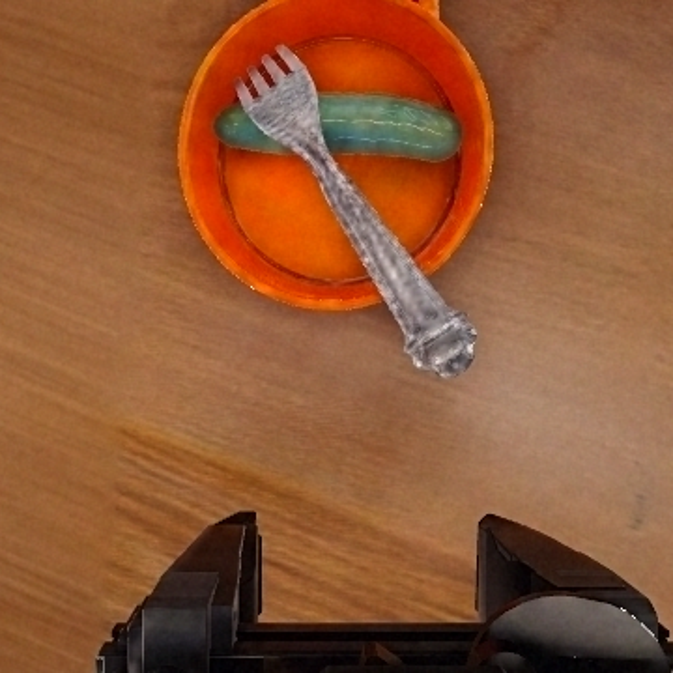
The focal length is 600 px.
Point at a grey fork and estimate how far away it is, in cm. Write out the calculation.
Pixel: (427, 329)
Endpoints: (273, 86), (461, 372)
Size in pixels = sqrt((461 - 273)^2 + (372 - 86)^2) = 342 px
Physical size ≈ 10.0 cm
Distance = focal length * physical size / size in pixels = 600 * 10.0 / 342 = 17.5 cm
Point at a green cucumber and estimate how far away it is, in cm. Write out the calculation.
Pixel: (386, 116)
Endpoints: (321, 119), (463, 132)
Size in pixels = sqrt((463 - 321)^2 + (132 - 119)^2) = 143 px
Physical size ≈ 4.2 cm
Distance = focal length * physical size / size in pixels = 600 * 4.2 / 143 = 17.6 cm
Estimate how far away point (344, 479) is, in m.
0.215
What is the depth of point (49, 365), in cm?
22.3
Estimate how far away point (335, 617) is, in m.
0.222
